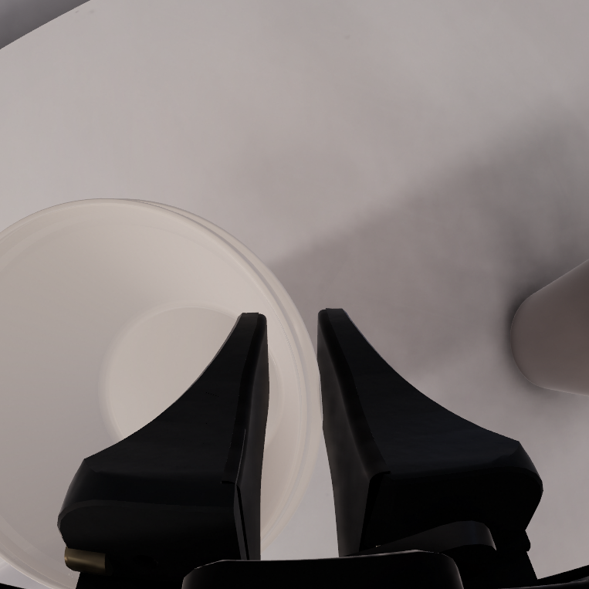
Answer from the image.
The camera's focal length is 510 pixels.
| larger camera distance point x=76, y=170 or point x=194, y=447 | point x=76, y=170 |
| depth reading for point x=110, y=86 | 31 cm |
| viewer distance to point x=519, y=239 | 30 cm |
| depth at point x=423, y=337 | 29 cm |
| distance camera to point x=222, y=141 | 30 cm |
